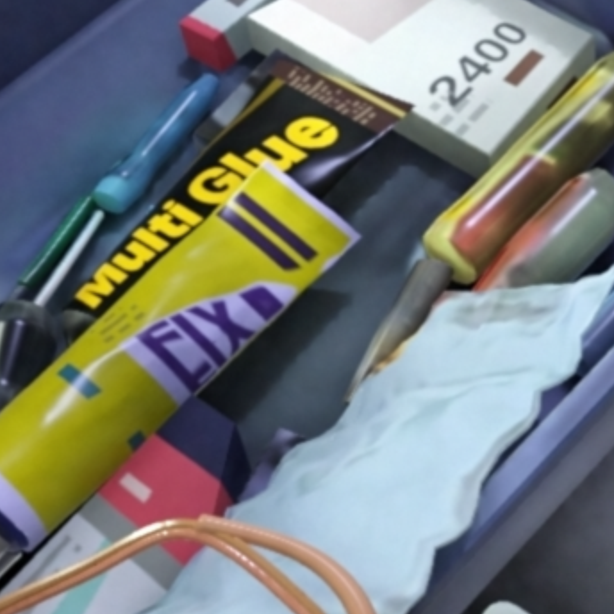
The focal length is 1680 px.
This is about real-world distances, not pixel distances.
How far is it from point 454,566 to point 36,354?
15.0 centimetres

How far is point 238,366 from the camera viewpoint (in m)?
0.463

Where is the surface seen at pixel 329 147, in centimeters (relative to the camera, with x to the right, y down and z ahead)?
(0.6, -4.6, 48.2)

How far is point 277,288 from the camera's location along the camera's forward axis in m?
0.448

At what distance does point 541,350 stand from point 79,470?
0.373 ft

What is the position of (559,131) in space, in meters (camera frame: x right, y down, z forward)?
(0.071, -0.050, 0.470)

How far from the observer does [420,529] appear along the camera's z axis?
35.3 cm

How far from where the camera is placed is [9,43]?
52.7 cm

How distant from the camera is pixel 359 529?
1.193 feet

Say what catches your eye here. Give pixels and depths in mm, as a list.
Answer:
- yellow glue tube (113,372): 417 mm

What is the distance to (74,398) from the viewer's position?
0.411 meters

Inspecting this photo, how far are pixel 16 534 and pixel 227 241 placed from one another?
0.096 meters

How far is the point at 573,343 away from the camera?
0.386 m

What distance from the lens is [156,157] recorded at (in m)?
0.501
